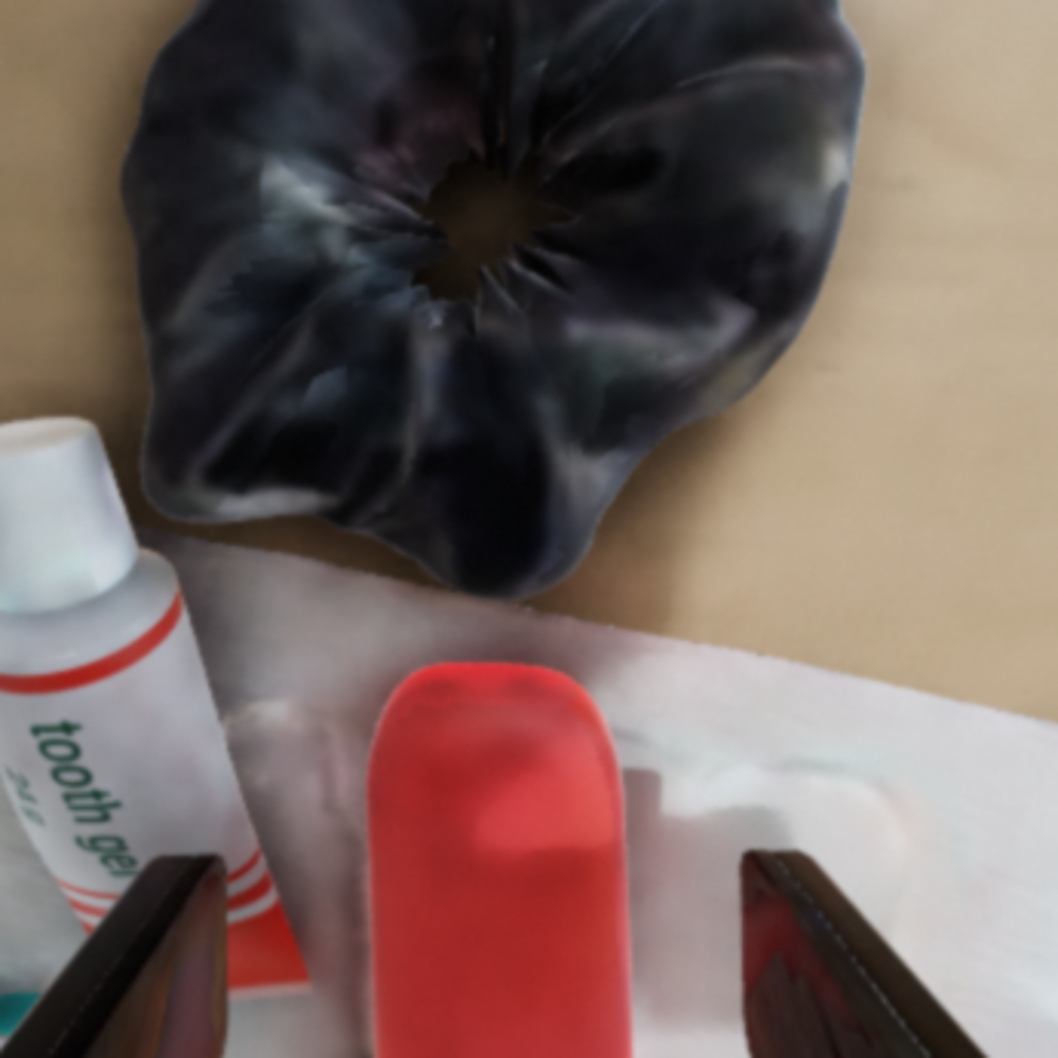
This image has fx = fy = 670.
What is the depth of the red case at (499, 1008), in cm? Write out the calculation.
True span: about 3.7 cm
Opposite edges: (374, 1012), (631, 1005)
Apparent span = sqrt((631 - 374)^2 + (1012 - 1005)^2) = 257 px
Distance = focal length * true span / apparent span = 670 * 3.7 / 257 = 9.6 cm
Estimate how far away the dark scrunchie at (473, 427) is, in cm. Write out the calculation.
True span: about 8.3 cm
Opposite edges: (138, 117), (818, 294)
Apparent span = sqrt((818 - 138)^2 + (294 - 117)^2) = 703 px
Distance = focal length * true span / apparent span = 670 * 8.3 / 703 = 7.9 cm
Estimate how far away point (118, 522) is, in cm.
8.6
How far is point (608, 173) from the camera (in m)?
0.078
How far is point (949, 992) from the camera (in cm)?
11.5
